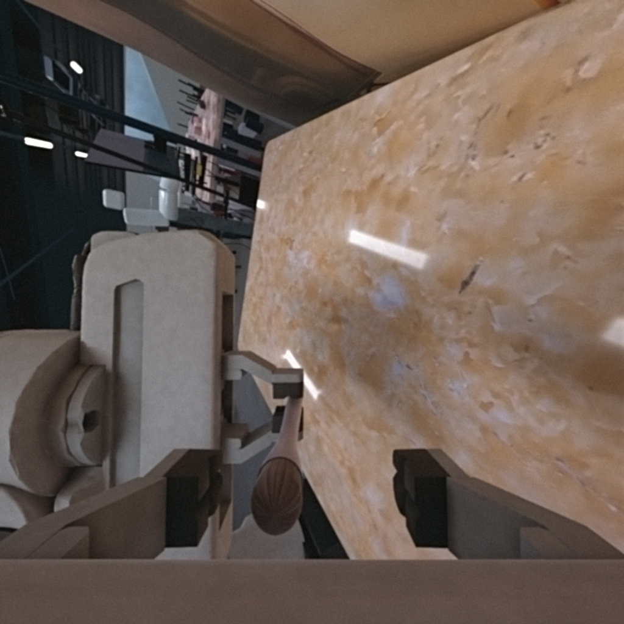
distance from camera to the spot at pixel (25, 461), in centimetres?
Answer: Close to 10.7 cm.
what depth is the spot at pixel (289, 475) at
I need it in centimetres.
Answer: Depth: 6.8 cm.
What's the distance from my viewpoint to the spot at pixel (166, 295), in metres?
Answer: It's about 0.131 m away.
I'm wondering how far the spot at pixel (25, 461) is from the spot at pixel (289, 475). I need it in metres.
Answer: I get 0.127 m.
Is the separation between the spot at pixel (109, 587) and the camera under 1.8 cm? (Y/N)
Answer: N
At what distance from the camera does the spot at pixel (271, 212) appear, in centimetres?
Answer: The camera is 69.2 cm from the spot at pixel (271, 212).
